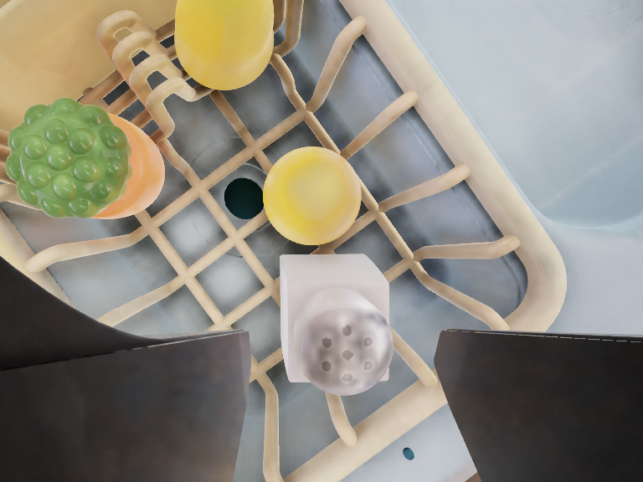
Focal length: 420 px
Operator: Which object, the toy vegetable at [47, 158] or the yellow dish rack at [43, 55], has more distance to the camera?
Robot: the yellow dish rack
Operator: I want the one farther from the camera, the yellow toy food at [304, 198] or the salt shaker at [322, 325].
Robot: the yellow toy food
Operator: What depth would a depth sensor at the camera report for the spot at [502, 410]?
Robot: about 8 cm
